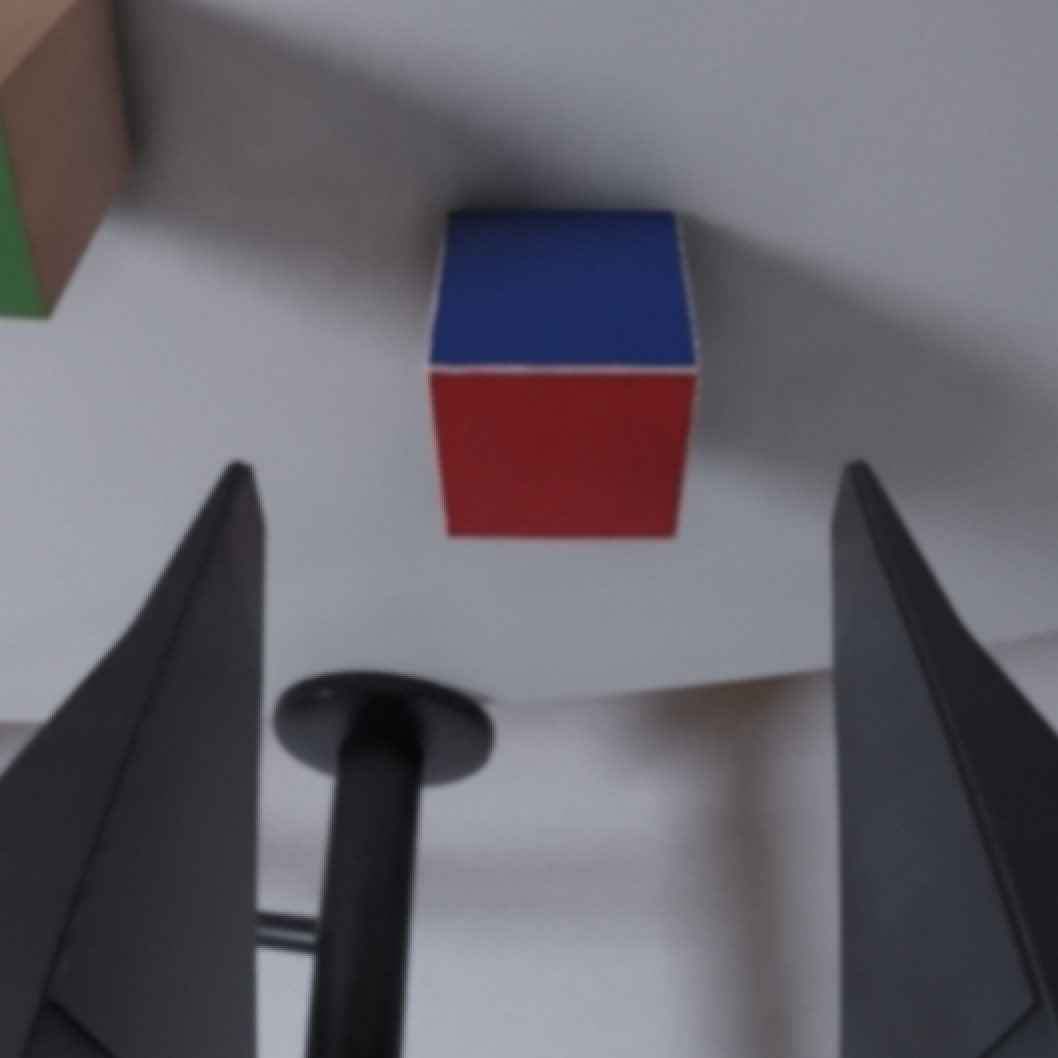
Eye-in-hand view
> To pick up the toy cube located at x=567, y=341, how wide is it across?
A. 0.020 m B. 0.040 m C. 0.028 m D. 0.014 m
B.
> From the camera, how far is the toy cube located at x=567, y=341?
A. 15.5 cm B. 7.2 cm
A.
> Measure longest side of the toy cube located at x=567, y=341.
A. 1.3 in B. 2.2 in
B.
